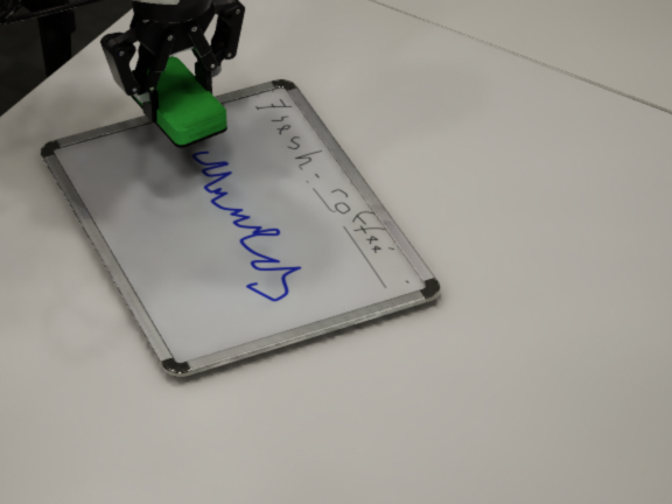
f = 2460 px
The Euclidean distance from the whiteboard at pixel (188, 222) to the green eraser at pixel (195, 116) measures 0.1 m.
A straight line from pixel (415, 254) to pixel (614, 336) would be 0.2 m long.
The distance from the camera to pixel (658, 32) is 2.6 m.
